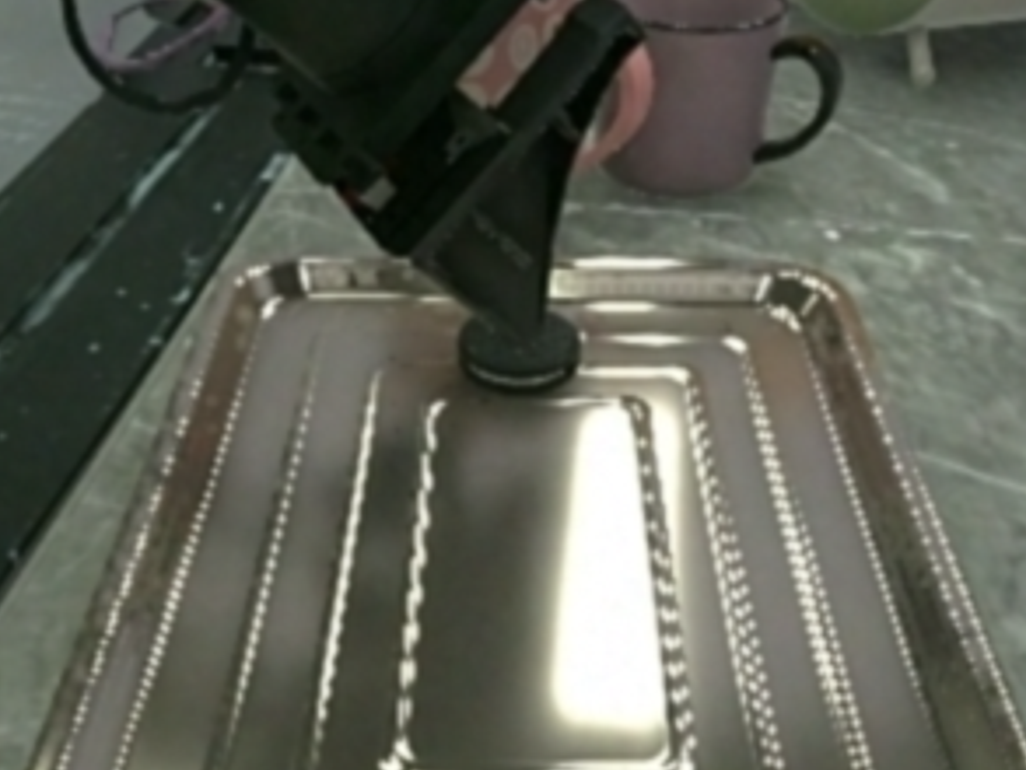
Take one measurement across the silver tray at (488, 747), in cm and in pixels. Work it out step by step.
Real size ≈ 25.2 cm
Edges: (61, 675), (1011, 689)
Apparent size = √((1011 - 61)² + (689 - 675)²) = 950 px
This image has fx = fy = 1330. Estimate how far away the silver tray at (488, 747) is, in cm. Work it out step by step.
Depth = focal length · real size / apparent size = 1330 · 25.2 / 950 = 35.3 cm
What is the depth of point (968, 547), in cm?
42.2
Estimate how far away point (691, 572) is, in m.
0.405
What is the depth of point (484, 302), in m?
0.437
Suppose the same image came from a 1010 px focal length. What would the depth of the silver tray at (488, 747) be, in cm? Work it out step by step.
Depth = focal length · real size / apparent size = 1010 · 25.2 / 950 = 26.8 cm
